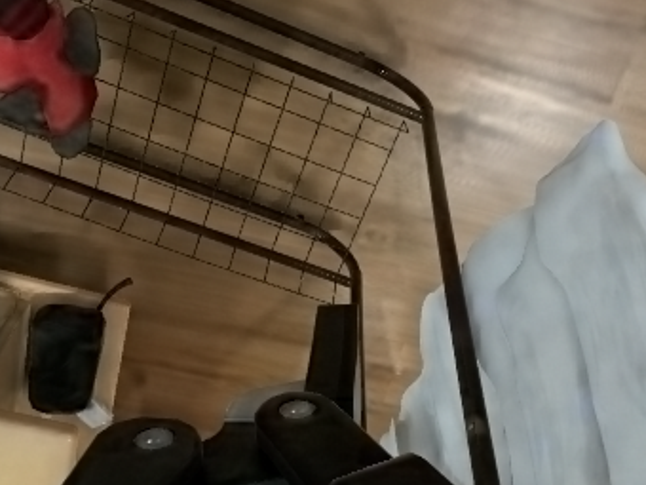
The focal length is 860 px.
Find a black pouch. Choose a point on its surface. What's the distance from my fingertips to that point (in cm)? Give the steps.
Where the fingertips would meet: at (535, 333), depth: about 16.8 cm
Black pouch: at (80, 347), depth: about 137.0 cm
Ahead = object depth - fingertip depth = 137.0 - 16.8 = 120.2 cm
Right of the fingertips: about -51.0 cm
Down from the fingertips: about 3.9 cm
Straight-line distance = sqrt(ahead^2 + right^2 + down^2) = sqrt(120.2^2 + (-51.0)^2 + 3.9^2) = 130.6 cm
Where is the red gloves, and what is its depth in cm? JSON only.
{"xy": [40, 58], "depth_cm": 112.2}
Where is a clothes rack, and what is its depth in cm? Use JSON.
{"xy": [460, 339], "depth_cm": 76.5}
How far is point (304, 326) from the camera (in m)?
1.604
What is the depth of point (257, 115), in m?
1.372
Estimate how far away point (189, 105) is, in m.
1.361
